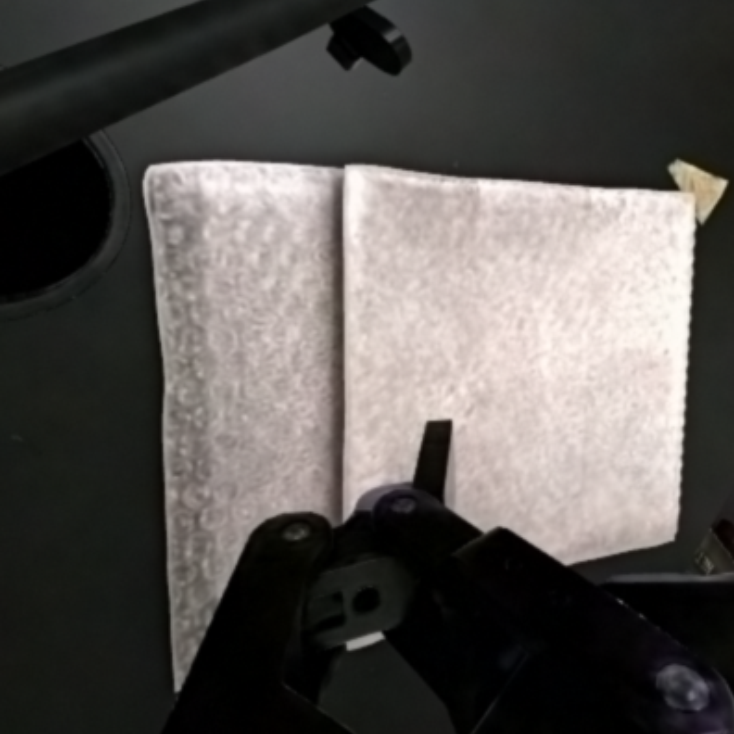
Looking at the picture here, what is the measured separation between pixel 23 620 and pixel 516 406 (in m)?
0.21

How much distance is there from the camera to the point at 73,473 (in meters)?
0.24

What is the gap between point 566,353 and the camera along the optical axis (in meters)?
0.29

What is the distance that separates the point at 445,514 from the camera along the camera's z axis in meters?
0.11

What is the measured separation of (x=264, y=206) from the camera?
236mm

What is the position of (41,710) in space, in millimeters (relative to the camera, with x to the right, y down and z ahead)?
(-112, 122, 258)

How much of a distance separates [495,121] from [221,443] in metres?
0.19

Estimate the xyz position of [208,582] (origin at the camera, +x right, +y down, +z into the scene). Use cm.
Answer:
(-5.8, 8.4, 26.3)

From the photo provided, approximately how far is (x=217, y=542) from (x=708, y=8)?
39.7 cm

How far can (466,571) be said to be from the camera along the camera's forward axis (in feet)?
0.29

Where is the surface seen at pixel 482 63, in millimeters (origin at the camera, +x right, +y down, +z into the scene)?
(57, -148, 257)

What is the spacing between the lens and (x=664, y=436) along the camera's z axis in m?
0.32

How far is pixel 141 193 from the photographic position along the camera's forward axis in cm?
22.6

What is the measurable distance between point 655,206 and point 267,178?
0.20m

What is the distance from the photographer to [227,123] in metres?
0.23

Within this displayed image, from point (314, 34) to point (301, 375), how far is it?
0.14 meters

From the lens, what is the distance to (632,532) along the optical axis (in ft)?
1.08
